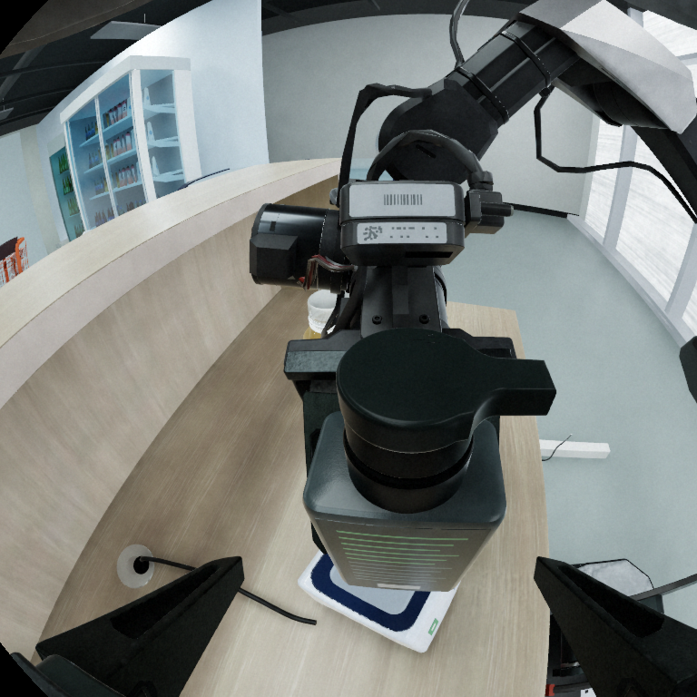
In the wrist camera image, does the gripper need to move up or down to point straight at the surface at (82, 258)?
Up, in the image.
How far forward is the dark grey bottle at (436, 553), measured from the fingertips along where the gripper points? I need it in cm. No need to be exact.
About 1cm.
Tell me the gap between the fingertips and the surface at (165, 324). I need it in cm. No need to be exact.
About 43cm.
